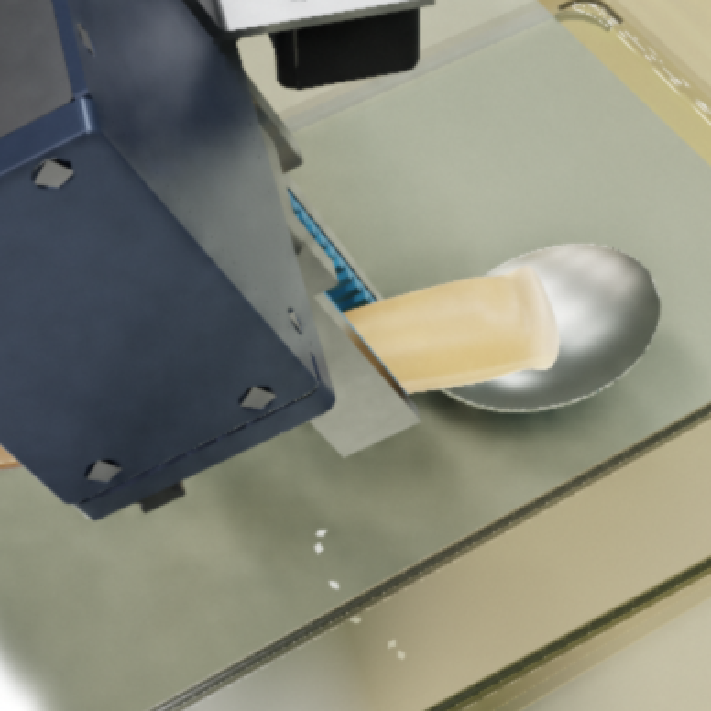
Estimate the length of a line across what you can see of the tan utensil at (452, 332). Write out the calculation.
Real span ~ 2.0 cm
Opposite edges: (442, 284), (464, 384)
Apparent span = sqrt((464 - 442)**2 + (384 - 284)**2) = 102 px
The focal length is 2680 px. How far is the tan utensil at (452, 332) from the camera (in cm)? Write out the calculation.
Depth = focal length * real span / apparent span = 2680 * 2.0 / 102 = 52.5 cm
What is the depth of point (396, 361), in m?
0.504
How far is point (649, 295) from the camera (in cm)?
55.3
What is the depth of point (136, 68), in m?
0.367
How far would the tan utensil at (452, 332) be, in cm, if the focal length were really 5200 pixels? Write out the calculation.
Depth = focal length * real span / apparent span = 5200 * 2.0 / 102 = 102.0 cm
